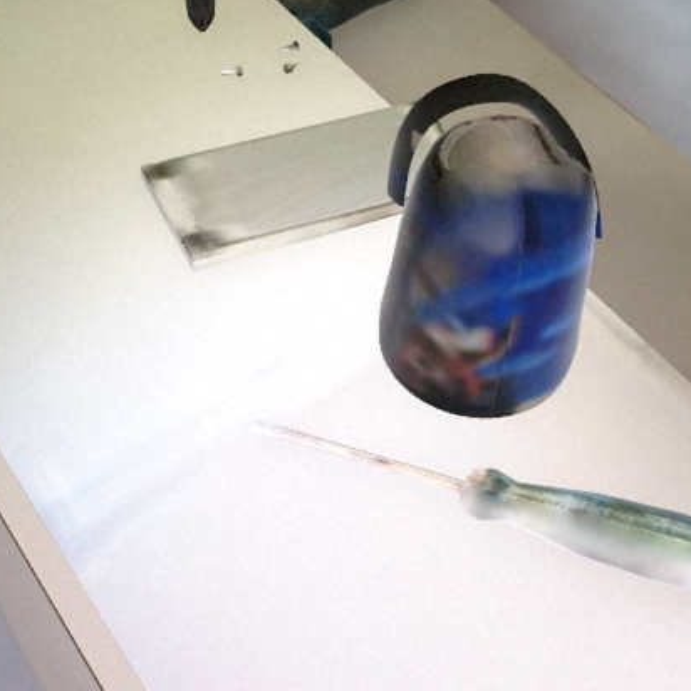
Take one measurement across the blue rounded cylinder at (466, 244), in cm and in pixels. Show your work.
Actual size: about 8.7 cm
Endpoints: (396, 240), (593, 253)
Size in the image = sqrt((593 - 396)^2 + (253 - 240)^2) = 197 px
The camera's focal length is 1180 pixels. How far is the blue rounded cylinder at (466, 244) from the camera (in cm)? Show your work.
Depth = focal length * actual size / size in the image = 1180 * 8.7 / 197 = 52.1 cm
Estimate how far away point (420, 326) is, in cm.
53.7
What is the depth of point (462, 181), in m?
0.490
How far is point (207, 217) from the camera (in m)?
0.632
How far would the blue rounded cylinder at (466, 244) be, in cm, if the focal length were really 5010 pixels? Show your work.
Depth = focal length * actual size / size in the image = 5010 * 8.7 / 197 = 221.3 cm
